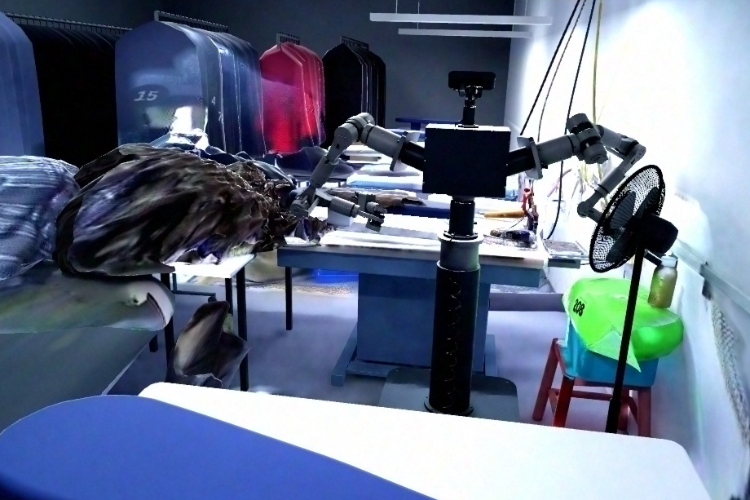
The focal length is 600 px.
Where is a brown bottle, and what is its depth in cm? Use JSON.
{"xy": [664, 277], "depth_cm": 209.0}
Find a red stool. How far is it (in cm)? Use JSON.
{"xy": [565, 389], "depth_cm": 221.2}
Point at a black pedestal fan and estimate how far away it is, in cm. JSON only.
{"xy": [645, 227], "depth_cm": 179.5}
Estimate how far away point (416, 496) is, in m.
0.834
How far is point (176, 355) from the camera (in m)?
2.397
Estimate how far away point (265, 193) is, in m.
2.590
